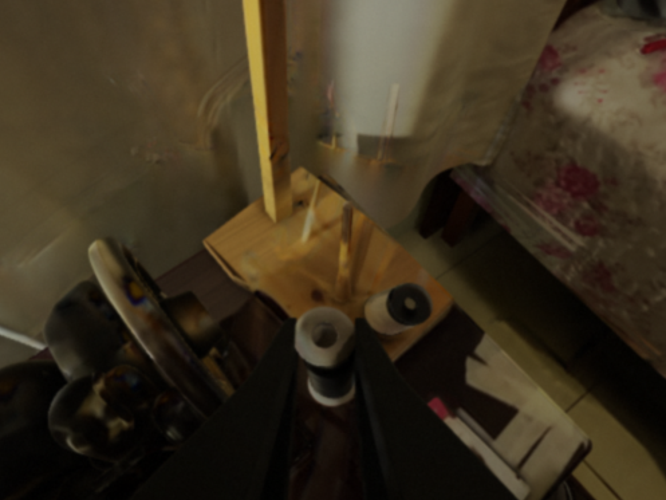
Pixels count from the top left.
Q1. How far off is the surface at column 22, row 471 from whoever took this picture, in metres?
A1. approximately 0.188 metres

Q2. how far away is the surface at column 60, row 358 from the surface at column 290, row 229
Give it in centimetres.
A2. approximately 28.6 centimetres

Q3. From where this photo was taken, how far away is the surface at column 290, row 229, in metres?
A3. approximately 0.452 metres

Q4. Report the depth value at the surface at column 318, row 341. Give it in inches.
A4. approximately 5.0 inches

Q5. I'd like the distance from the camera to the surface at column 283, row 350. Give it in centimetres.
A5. approximately 10.0 centimetres

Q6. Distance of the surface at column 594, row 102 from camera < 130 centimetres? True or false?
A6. true

